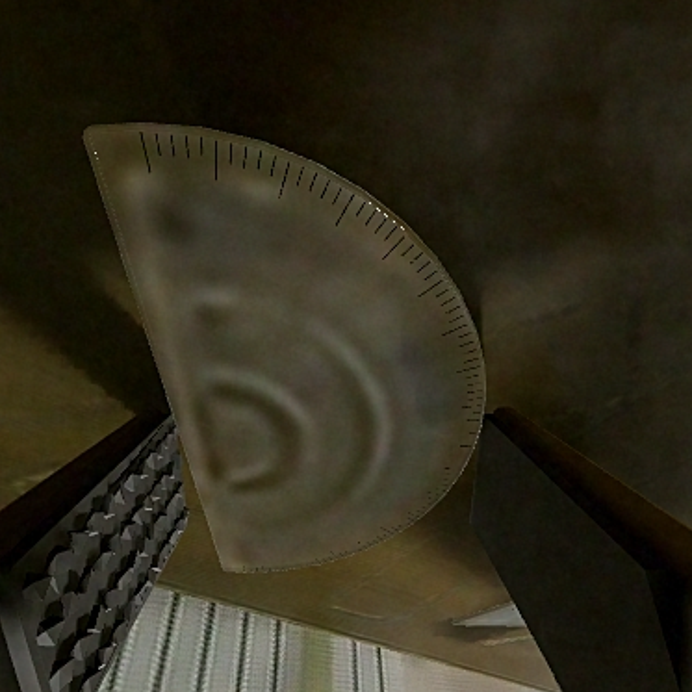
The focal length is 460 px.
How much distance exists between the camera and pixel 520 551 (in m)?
0.066

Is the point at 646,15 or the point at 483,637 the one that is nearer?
the point at 646,15

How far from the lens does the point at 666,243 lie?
0.289 feet

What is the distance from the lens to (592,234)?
0.087 meters

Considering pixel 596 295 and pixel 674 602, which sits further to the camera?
pixel 596 295

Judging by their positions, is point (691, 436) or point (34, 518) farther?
point (691, 436)

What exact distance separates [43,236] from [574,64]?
0.283 ft

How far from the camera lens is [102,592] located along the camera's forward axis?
0.053 m

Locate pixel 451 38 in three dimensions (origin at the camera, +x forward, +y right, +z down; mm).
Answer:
(71, 14, -38)

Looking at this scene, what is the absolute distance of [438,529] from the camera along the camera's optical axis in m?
0.138

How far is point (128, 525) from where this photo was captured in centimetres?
6.0

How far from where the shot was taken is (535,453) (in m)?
0.068

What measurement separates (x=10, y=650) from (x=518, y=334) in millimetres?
96

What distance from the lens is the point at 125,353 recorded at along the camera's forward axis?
9.7cm

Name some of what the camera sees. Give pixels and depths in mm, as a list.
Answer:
- clear half circle protractor [299,305]: 73 mm

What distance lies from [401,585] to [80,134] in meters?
0.161

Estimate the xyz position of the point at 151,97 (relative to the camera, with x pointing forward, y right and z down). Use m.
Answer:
(0.073, -0.028, -0.033)
